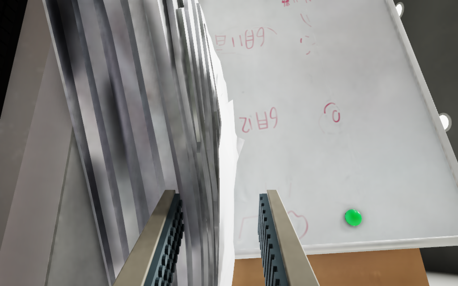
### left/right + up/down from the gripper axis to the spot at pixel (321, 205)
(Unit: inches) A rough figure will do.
The gripper should go 7 inches to the right and 9 inches down.

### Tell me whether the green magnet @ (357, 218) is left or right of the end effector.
Pretty sure it's right.

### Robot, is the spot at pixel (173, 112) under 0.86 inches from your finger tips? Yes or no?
no

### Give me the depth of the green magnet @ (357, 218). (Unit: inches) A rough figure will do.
About 19 inches.

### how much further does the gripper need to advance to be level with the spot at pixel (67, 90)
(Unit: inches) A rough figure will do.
1 inch along the approach axis.

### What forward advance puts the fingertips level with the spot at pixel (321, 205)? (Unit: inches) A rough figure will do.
Around 13 inches to go.

